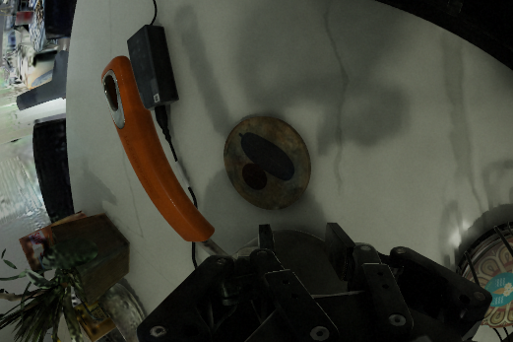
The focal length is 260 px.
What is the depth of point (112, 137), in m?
0.427
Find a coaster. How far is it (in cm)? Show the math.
Position in the image: (257, 153)
Endpoints: (267, 116), (267, 209)
Apparent size = 209 - 116 = 93 px
True size ≈ 9.8 cm
Depth = focal length · true size / apparent size = 260 · 9.8 / 93 = 27.4 cm
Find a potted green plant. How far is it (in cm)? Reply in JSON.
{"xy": [96, 237], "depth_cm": 48.9}
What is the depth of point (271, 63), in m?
0.230
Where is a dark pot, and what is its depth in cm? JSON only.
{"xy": [188, 221], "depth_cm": 16.8}
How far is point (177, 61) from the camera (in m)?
0.289
